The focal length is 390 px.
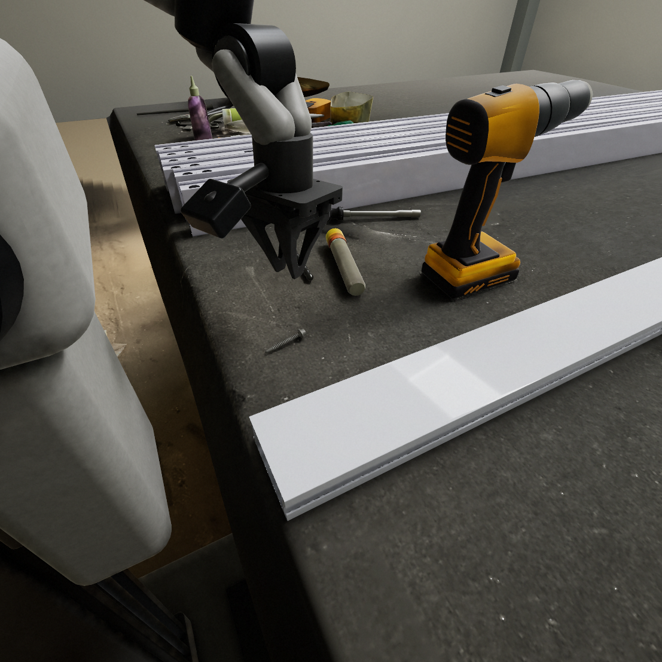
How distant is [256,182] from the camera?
13.72 inches

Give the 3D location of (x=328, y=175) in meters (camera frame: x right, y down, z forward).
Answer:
(-0.004, -0.275, 0.686)

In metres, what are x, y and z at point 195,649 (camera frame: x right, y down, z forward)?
(-0.305, 0.720, 0.897)

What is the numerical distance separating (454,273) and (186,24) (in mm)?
388

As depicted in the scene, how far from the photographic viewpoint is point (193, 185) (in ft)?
2.101

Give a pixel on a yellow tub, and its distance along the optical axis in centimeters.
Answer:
[342,103], 119.9 centimeters

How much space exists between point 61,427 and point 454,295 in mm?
454

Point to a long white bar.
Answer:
(385, 402)

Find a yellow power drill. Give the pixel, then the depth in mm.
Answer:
(518, 112), 400 mm

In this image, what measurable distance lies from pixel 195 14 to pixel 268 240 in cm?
19.7

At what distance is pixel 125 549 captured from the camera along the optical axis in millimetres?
353

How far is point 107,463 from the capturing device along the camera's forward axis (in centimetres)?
28.4

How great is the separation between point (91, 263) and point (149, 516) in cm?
23.5

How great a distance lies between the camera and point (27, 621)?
16.21 inches

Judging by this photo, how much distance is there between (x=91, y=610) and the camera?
0.475 metres

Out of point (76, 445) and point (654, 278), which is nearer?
point (76, 445)

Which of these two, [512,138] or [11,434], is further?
[512,138]

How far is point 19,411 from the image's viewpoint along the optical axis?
0.221m

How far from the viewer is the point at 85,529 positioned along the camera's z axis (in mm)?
311

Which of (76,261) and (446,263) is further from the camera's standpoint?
(446,263)
